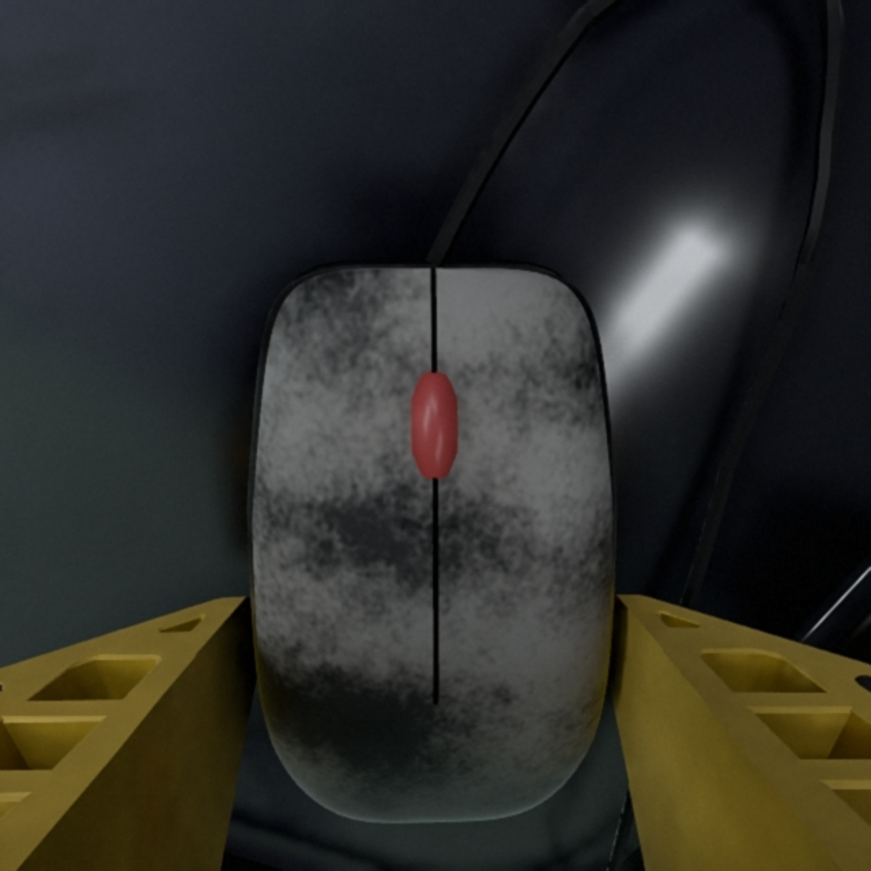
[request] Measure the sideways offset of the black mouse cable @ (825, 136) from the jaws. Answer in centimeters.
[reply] 5.9 cm right
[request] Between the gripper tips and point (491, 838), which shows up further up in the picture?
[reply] the gripper tips
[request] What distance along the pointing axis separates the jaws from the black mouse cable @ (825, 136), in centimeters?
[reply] 2.3 cm
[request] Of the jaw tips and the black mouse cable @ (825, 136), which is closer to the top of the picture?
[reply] the black mouse cable @ (825, 136)
